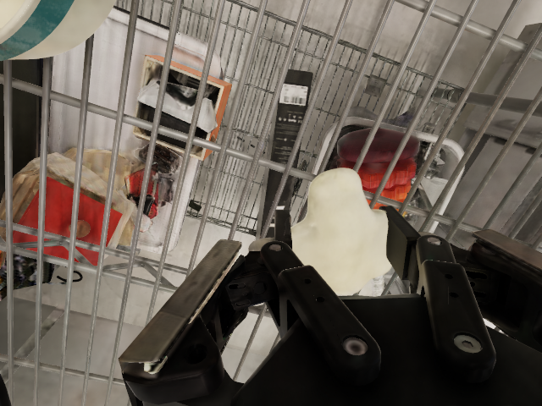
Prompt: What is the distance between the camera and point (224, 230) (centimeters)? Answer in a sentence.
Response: The depth of point (224, 230) is 102.9 cm.

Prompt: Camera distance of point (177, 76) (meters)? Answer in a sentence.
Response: In this image, the depth of point (177, 76) is roughly 0.531 m.

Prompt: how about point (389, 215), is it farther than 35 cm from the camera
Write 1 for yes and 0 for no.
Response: 0

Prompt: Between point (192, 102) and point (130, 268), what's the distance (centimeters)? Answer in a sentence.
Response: Measured point to point, point (192, 102) and point (130, 268) are 36.3 cm apart.

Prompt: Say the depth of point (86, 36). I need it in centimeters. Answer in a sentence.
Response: Point (86, 36) appears at a camera distance of 14.6 cm.

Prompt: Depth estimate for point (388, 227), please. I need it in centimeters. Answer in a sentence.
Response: The range from the camera to point (388, 227) is 15.2 cm.

